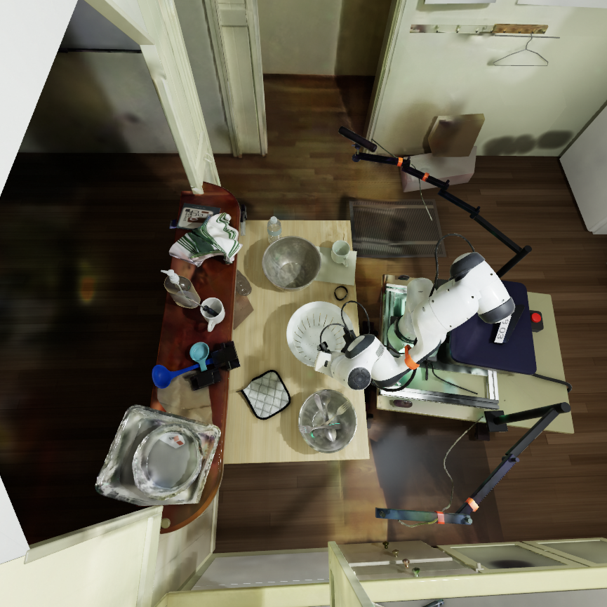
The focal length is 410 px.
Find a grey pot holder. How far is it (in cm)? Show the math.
Pixel: (271, 392)
Edge pixels: (253, 378), (280, 411)
Size in pixels = sqrt((280 - 253)^2 + (411 - 378)^2) = 43 px
Physical size: about 16.7 cm
Distance = focal length * physical size / size in pixels = 410 * 16.7 / 43 = 159.2 cm
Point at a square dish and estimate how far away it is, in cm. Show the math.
Pixel: (169, 466)
Edge pixels: (110, 446), (207, 474)
Size in pixels = sqrt((207 - 110)^2 + (474 - 446)^2) = 101 px
Physical size: about 32.5 cm
Distance = focal length * physical size / size in pixels = 410 * 32.5 / 101 = 131.9 cm
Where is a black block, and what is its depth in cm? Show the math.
Pixel: (231, 358)
Edge pixels: (205, 362), (237, 353)
Size in pixels = sqrt((237 - 205)^2 + (362 - 353)^2) = 33 px
Physical size: about 12.3 cm
Distance = focal length * physical size / size in pixels = 410 * 12.3 / 33 = 152.8 cm
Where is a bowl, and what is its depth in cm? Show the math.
Pixel: (302, 275)
Edge pixels: (271, 242), (311, 282)
Size in pixels = sqrt((311 - 271)^2 + (282 - 242)^2) = 57 px
Physical size: about 25.6 cm
Distance = focal length * physical size / size in pixels = 410 * 25.6 / 57 = 184.1 cm
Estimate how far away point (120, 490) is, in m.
1.275
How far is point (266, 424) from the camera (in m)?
1.573
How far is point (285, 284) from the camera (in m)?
1.847
